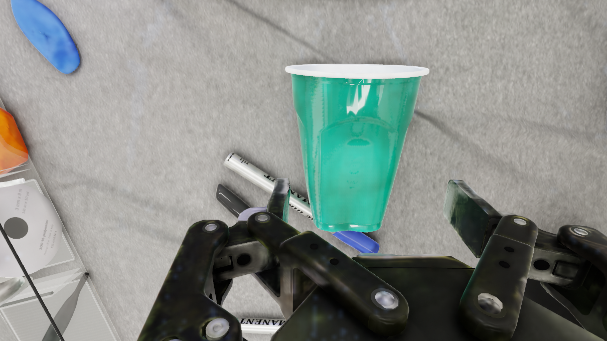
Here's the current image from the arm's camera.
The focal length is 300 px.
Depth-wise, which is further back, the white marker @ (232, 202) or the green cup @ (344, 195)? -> white marker
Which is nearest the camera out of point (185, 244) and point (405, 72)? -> point (185, 244)
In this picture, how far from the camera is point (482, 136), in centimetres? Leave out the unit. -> 26.2
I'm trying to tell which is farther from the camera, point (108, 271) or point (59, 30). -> point (108, 271)
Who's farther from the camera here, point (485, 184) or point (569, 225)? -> point (485, 184)
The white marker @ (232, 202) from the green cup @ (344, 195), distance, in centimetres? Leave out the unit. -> 10.9
